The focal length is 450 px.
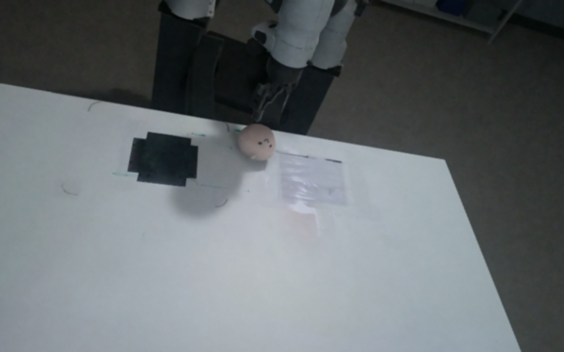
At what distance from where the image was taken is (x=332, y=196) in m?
1.134

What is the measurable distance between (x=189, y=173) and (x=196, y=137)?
11.9 cm

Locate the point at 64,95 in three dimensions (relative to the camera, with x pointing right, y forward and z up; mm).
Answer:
(-520, 1081, 193)

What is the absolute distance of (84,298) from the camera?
2.619 feet

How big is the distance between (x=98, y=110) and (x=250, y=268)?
1.756 ft

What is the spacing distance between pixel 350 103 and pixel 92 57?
4.710 ft

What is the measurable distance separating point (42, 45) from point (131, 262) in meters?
1.818

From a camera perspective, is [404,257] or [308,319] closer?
[308,319]

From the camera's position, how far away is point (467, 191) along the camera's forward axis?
98.06 inches

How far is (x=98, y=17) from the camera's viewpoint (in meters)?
2.490

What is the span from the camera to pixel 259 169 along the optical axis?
1.119 metres

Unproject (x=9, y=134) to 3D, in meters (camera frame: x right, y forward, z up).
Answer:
(-0.584, 0.966, 0.089)

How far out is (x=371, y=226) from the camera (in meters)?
1.110

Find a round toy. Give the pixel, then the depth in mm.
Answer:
[256, 146], 1076 mm

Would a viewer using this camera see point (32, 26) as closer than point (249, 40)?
No

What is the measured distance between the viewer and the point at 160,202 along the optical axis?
38.28 inches

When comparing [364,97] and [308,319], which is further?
[364,97]

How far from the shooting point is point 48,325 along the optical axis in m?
0.754
